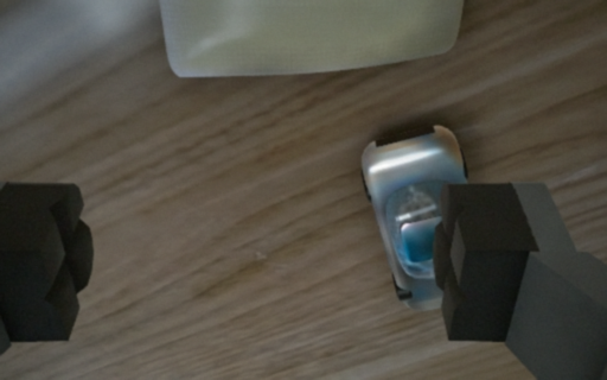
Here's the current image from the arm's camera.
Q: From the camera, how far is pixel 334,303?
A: 25.9cm
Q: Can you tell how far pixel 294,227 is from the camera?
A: 23.6cm
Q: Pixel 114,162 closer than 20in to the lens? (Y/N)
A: Y
